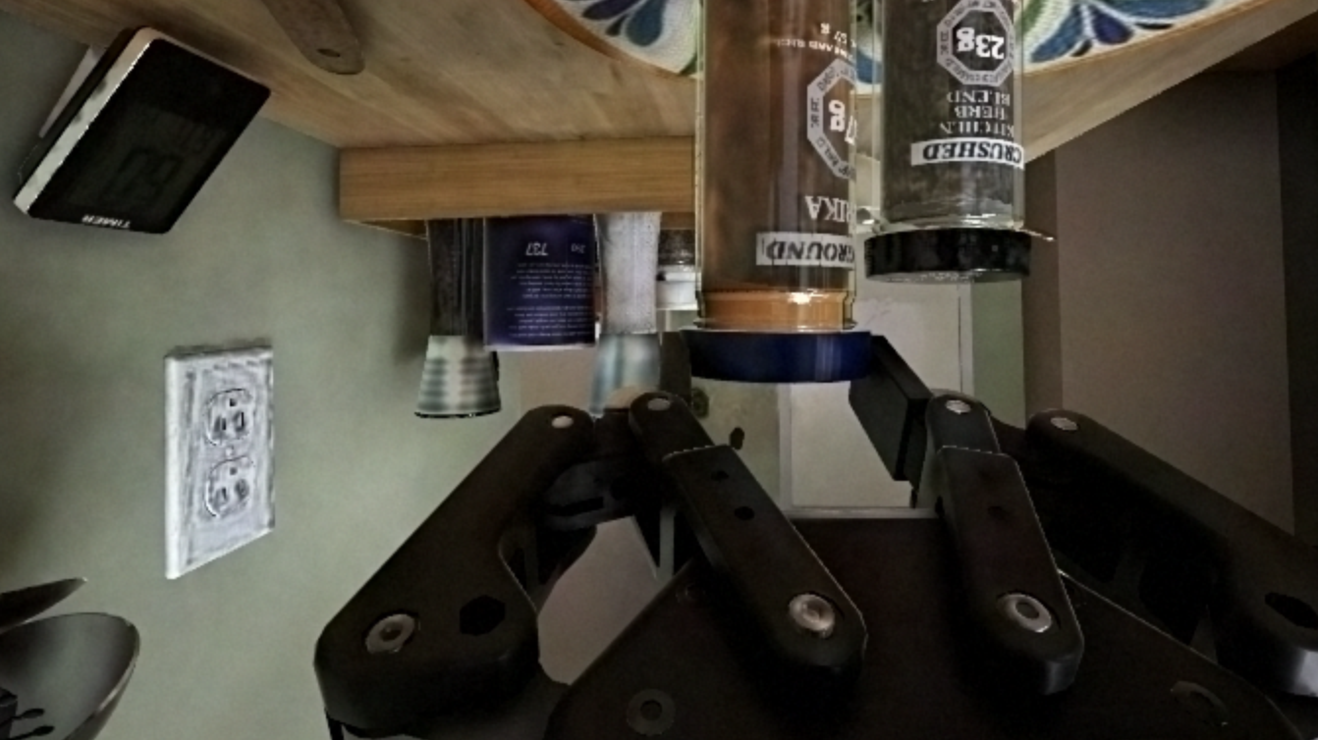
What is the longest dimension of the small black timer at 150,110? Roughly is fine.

9cm

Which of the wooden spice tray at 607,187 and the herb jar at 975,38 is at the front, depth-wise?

the herb jar

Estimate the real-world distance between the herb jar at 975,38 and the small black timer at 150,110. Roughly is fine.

32cm

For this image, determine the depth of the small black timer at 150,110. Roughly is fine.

25cm

